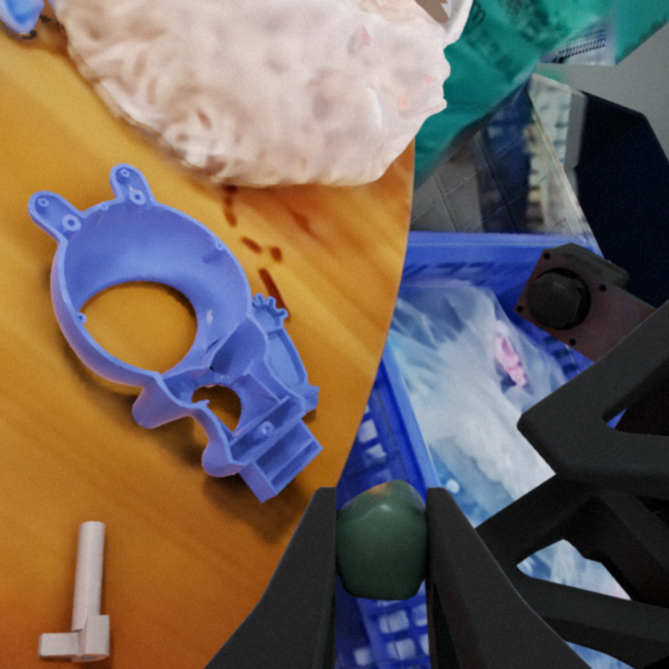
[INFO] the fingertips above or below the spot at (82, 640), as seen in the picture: above
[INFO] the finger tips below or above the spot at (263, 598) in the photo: above
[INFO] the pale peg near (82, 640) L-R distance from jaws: left 7.0 centimetres
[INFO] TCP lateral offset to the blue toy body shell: left 4.5 centimetres
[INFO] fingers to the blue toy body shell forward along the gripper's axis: 11.0 centimetres
